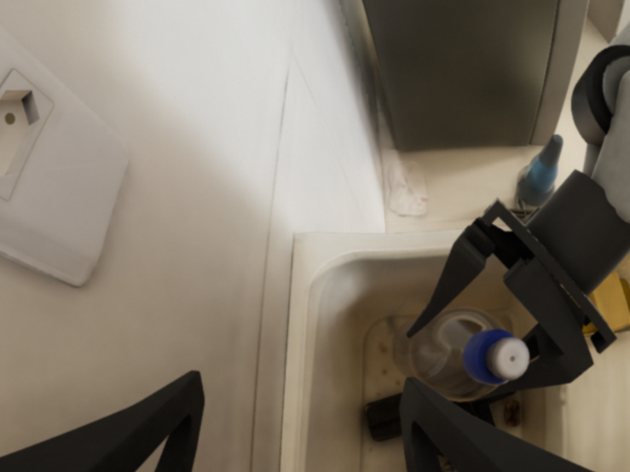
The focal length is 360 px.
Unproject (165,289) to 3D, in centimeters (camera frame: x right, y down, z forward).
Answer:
(-7.6, 2.7, 17.2)

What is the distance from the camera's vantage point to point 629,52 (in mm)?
119

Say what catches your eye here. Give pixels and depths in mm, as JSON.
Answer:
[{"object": "crumpled wrapper", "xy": [412, 181], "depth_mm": 1352}, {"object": "large grey appliance", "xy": [569, 27], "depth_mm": 762}]

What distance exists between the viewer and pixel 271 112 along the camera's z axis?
0.34 meters

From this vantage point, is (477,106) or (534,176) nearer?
(534,176)

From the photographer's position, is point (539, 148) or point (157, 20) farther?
point (539, 148)

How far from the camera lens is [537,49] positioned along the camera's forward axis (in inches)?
34.40

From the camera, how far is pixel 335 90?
2.162 feet

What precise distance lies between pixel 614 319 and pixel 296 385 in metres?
0.38

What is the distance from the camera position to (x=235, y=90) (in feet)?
0.87

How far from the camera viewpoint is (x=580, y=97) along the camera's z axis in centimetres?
15.0

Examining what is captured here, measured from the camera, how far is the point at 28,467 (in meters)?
0.04

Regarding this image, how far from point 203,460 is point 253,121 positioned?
0.848 ft

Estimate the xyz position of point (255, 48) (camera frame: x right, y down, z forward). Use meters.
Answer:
(-0.055, -0.178, 0.308)

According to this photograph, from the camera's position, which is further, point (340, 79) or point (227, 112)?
point (340, 79)

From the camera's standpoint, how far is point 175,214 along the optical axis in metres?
0.19

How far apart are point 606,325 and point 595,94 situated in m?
0.12

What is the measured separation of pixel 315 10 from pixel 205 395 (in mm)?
649
